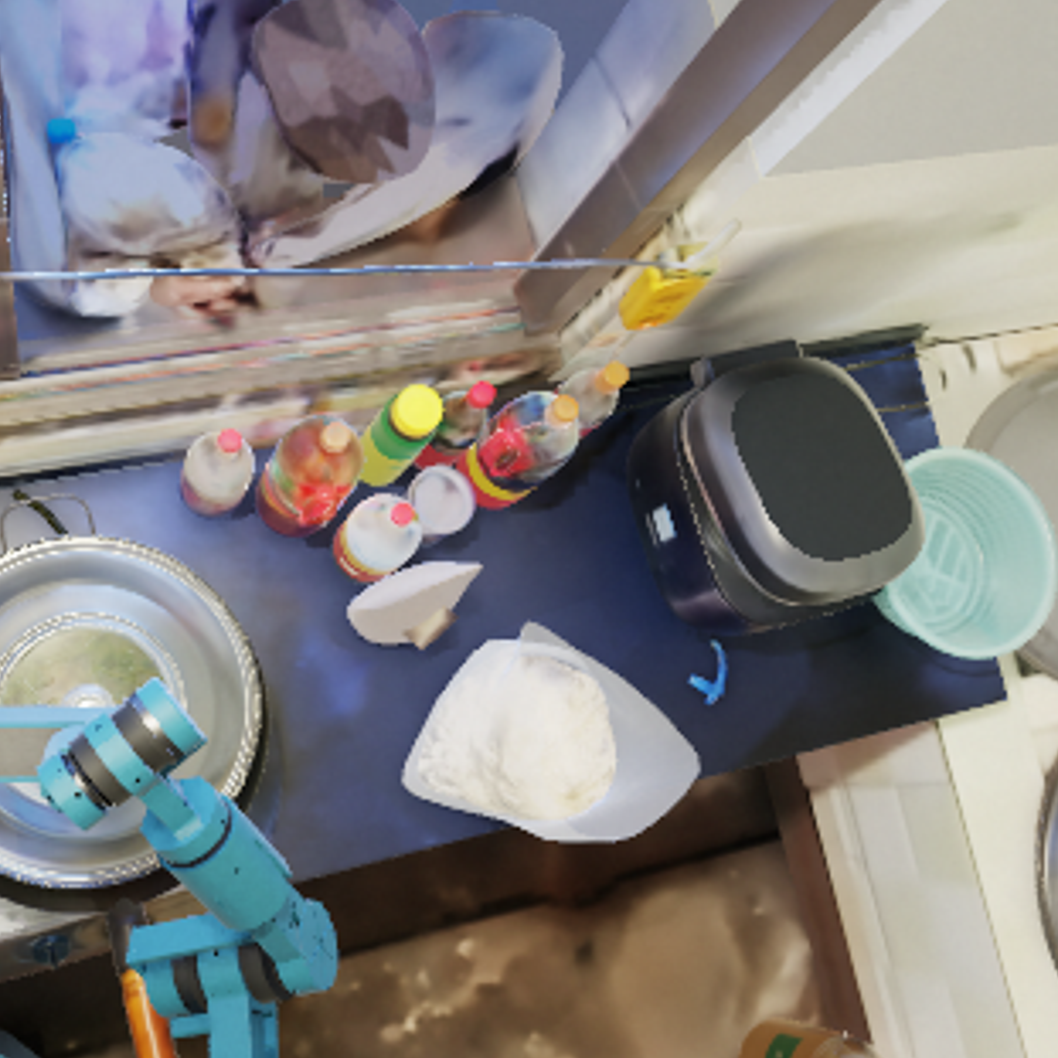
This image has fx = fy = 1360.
The real-world width of the white bag at (471, 739) is close to 0.29 m.
Width-wise, the black rice cooker comes in at 0.33 m.
The straight-line distance between the black wok at (130, 913) and the white bag at (471, 739) is 0.44 m.
The black rice cooker lies at roughly 1.59 m from the camera.
